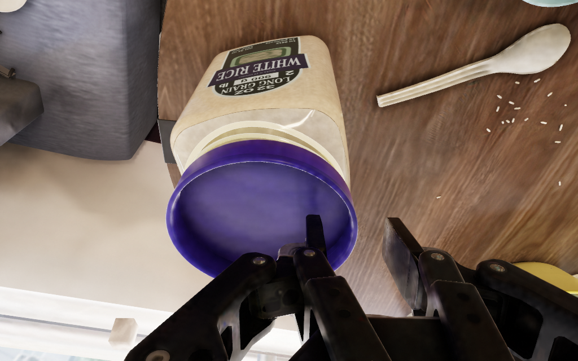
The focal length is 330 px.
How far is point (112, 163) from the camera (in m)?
1.262
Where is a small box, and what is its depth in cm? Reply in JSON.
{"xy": [119, 333], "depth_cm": 87.7}
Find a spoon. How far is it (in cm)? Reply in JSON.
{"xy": [536, 49], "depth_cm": 25.4}
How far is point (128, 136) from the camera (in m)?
1.116
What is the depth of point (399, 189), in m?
0.360
